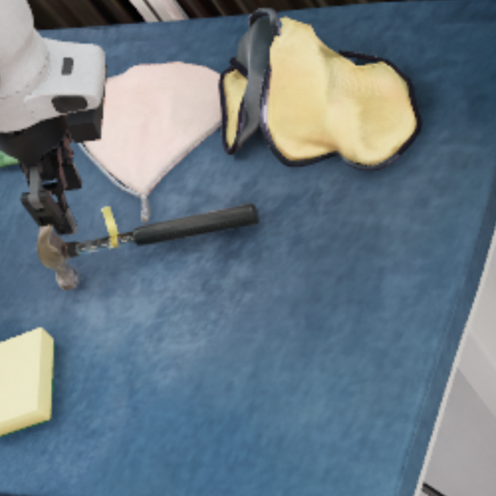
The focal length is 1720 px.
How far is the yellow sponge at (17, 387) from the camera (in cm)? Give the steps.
Real size ≈ 10.3 cm
Endpoints: (14, 432), (22, 333)
Size in the image = √((22 − 14)² + (432 − 333)²) = 99 px
Depth = focal length × real size ÷ size in the image = 1720 × 10.3 ÷ 99 = 178.9 cm
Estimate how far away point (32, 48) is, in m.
1.54
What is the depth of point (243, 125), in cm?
179.1
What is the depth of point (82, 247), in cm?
176.7
